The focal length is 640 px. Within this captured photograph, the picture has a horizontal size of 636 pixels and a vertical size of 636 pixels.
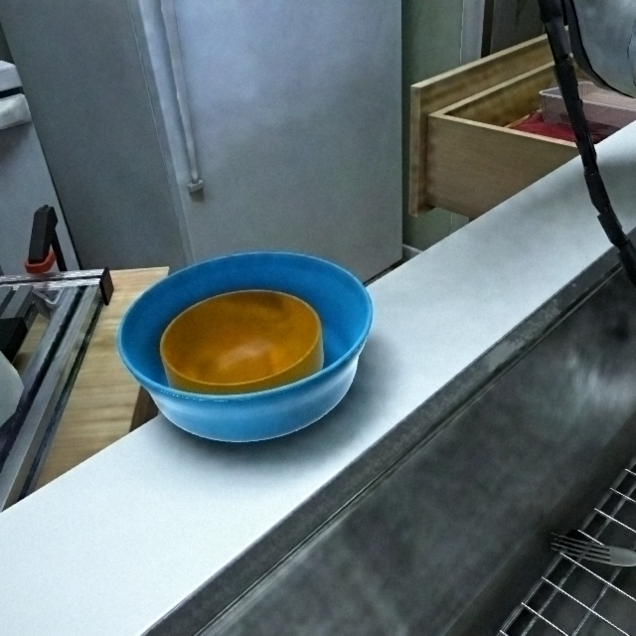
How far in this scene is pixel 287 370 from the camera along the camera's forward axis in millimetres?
275

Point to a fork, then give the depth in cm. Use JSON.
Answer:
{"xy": [619, 559], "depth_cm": 46.4}

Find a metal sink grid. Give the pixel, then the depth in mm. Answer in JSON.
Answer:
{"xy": [534, 587], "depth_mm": 456}

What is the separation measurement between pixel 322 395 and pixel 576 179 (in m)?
0.32

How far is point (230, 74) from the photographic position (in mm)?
1370

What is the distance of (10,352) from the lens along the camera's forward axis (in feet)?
2.09

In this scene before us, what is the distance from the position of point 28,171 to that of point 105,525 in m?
1.18

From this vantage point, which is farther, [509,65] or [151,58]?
[151,58]

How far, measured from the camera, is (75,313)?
2.305 ft

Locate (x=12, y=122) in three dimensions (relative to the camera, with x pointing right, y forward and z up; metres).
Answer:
(-0.562, 1.184, 0.359)

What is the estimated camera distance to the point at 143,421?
25.29 inches

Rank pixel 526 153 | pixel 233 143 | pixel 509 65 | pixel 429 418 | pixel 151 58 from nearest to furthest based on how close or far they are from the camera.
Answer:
pixel 429 418
pixel 526 153
pixel 509 65
pixel 151 58
pixel 233 143

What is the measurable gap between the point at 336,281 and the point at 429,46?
1.67m

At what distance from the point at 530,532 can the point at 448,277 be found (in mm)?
214

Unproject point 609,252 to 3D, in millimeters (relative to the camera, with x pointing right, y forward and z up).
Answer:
(183, 405, 41)

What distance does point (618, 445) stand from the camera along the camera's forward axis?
55.8cm

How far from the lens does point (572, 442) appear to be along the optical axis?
1.550 ft

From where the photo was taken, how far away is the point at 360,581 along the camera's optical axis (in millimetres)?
310

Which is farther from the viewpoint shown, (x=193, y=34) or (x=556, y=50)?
(x=193, y=34)
